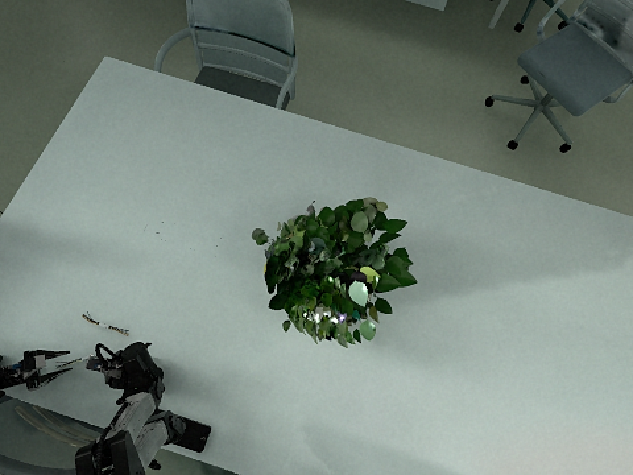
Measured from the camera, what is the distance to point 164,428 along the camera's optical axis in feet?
3.060

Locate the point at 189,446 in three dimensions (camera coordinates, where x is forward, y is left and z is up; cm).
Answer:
(105.0, 35.3, -59.0)

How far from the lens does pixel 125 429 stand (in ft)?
2.497

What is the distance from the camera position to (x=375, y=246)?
3.309ft

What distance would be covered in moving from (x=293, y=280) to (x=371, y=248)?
0.759 feet

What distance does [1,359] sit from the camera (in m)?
1.133

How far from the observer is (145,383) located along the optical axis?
0.968 metres

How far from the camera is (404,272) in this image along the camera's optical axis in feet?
3.135

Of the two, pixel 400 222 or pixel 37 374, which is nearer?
pixel 400 222

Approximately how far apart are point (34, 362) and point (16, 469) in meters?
0.242

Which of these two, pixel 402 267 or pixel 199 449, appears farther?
pixel 199 449

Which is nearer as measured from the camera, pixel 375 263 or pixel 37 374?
pixel 375 263

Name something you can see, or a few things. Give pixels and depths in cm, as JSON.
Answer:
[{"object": "green plant", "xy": [329, 280], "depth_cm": 95.9}]

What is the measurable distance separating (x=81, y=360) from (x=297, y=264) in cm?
73.8

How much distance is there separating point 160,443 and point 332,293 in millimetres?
547

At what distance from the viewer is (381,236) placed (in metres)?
1.021

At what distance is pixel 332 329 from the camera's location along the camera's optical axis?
96.9cm

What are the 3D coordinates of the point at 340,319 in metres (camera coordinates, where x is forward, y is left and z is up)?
(0.954, -0.068, -0.216)
